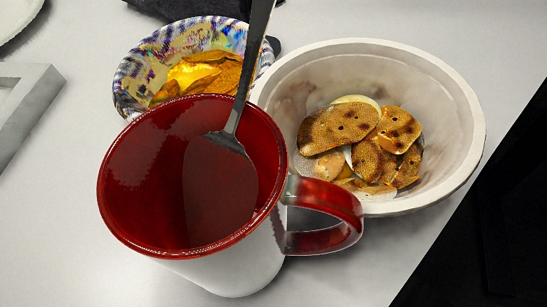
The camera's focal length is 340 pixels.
- I need the length of the brown snack located at (337, 117). (Unit: mm)
- About 67 mm
- distance camera the brown snack located at (337, 117)
(Unit: mm)
- About 275 mm
- What's the z-distance of the serving spatula located at (220, 181) from the camera (mm)?
- About 182 mm
